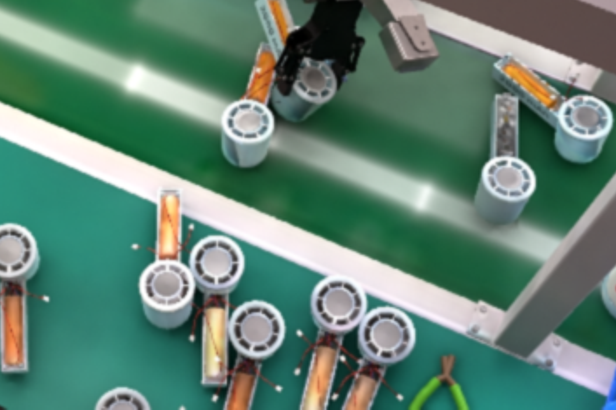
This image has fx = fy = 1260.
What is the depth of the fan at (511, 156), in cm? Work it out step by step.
Actual size ≈ 12.8 cm
Endpoints: (499, 225), (518, 118)
Size in the image = √((518 - 499)² + (225 - 118)²) = 109 px
Depth = focal length × actual size / size in the image = 1260 × 12.8 / 109 = 148.0 cm
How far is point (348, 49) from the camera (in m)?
1.40
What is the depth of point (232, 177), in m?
1.44
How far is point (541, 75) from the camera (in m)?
1.50
